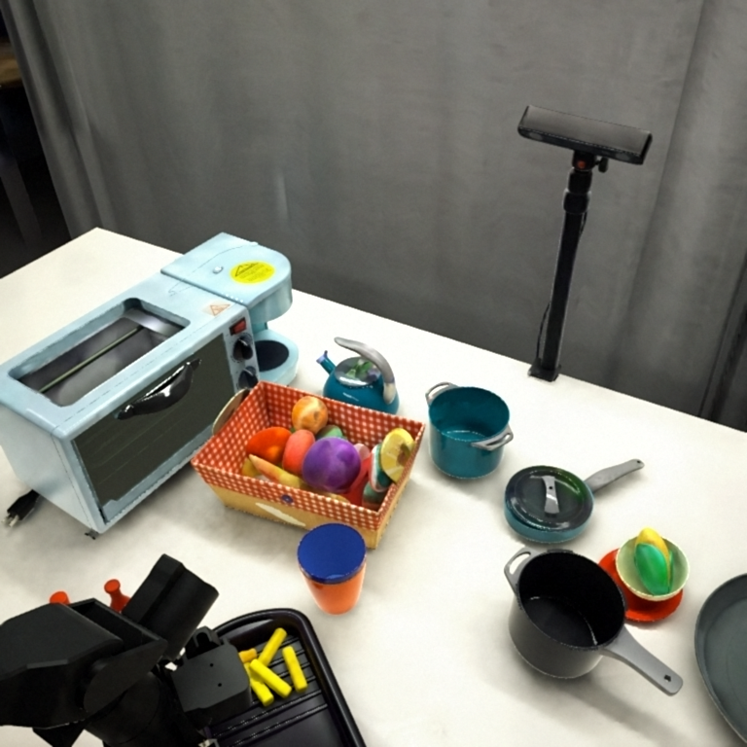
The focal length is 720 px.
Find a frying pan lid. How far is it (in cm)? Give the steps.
Pixel: (558, 487)
Endpoints: (506, 484), (591, 512)
Apparent span = √((591 − 506)² + (512 − 484)²) = 89 px
Real span ≈ 11.2 cm
Depth = focal length × real span / apparent span = 720 × 11.2 / 89 = 90.6 cm
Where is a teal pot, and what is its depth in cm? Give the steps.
Pixel: (458, 418)
Endpoints: (467, 386), (473, 478)
Apparent span = √((473 − 467)² + (478 − 386)²) = 92 px
Real span ≈ 13.5 cm
Depth = focal length × real span / apparent span = 720 × 13.5 / 92 = 105.7 cm
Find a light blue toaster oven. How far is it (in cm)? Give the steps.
Pixel: (216, 323)
Endpoints: (13, 471), (292, 302)
Apparent span = √((292 − 13)² + (471 − 302)²) = 326 px
Real span ≈ 44.9 cm
Depth = focal length × real span / apparent span = 720 × 44.9 / 326 = 99.2 cm
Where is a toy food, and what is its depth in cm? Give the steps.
Pixel: (659, 560)
Endpoints: (635, 563), (672, 559)
Apparent span = √((672 − 635)² + (563 − 559)²) = 37 px
Real span ≈ 4.2 cm
Depth = focal length × real span / apparent span = 720 × 4.2 / 37 = 81.7 cm
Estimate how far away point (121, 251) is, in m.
1.573
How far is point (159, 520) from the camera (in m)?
0.980
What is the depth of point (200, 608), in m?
0.570
